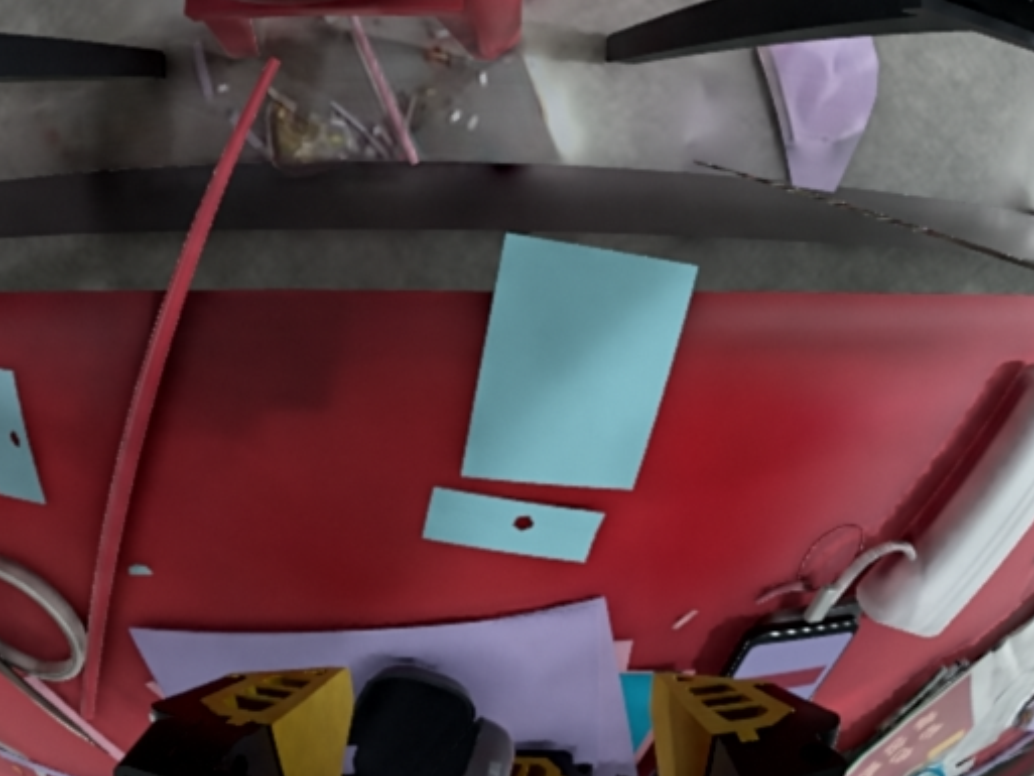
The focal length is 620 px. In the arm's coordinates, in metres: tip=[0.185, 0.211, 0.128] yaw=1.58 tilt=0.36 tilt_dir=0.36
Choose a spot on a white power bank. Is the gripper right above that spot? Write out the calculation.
White power bank: at (984, 474)
Going straight down, the gripper lands at: (480, 540)
Gap right in the image ≈ 0.231 m
Gap up in the image ≈ 0.005 m
Image right, in the arm's axes = (cos(yaw), sin(yaw)) = (cos(1.58), sin(1.58)) = (-0.009, 1.000)
Image up, in the arm's axes = (-sin(yaw), cos(yaw)) = (-1.000, -0.009)
Move = gap right × image right + gap up × image up = 0.231 × (-0.009, 1.000) + 0.005 × (-1.000, -0.009) = (-0.007, 0.231) m
Goal = tip + move = (0.185, 0.211) + (-0.007, 0.231) = (0.178, 0.442) m
Distance to move = √((-0.007)² + 0.231²) = 0.231 m
Lined up (within 0.02 m)? 0.231 ≥ 0.02, so no
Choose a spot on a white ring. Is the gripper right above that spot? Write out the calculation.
White ring: at (49, 603)
Going straight down, the gripper lands at: (480, 540)
Gap right in the image ≈ -0.201 m
Gap up in the image ≈ -0.041 m
Image right, in the arm's axes = (cos(yaw), sin(yaw)) = (cos(1.58), sin(1.58)) = (-0.009, 1.000)
Image up, in the arm's axes = (-sin(yaw), cos(yaw)) = (-1.000, -0.009)
Move = gap right × image right + gap up × image up = -0.201 × (-0.009, 1.000) + (-0.041) × (-1.000, -0.009) = (0.043, -0.201) m
Goal = tip + move = (0.185, 0.211) + (0.043, -0.201) = (0.228, 0.010) m
Distance to move = √(0.043² + (-0.201)²) = 0.206 m
Lined up (within 0.02 m)? 0.206 ≥ 0.02, so no
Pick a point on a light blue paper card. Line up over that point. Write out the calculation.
Light blue paper card: at (537, 373)
Going straight down, the gripper lands at: (480, 540)
Gap right in the image ≈ 0.021 m
Gap up in the image ≈ 0.068 m
Image right, in the arm's axes = (cos(yaw), sin(yaw)) = (cos(1.58), sin(1.58)) = (-0.009, 1.000)
Image up, in the arm's axes = (-sin(yaw), cos(yaw)) = (-1.000, -0.009)
Move = gap right × image right + gap up × image up = 0.021 × (-0.009, 1.000) + 0.068 × (-1.000, -0.009) = (-0.068, 0.020) m
Goal = tip + move = (0.185, 0.211) + (-0.068, 0.020) = (0.117, 0.231) m
Distance to move = √((-0.068)² + 0.020²) = 0.071 m
Lined up before moving (within 0.02 m)? 0.071 ≥ 0.02, so no
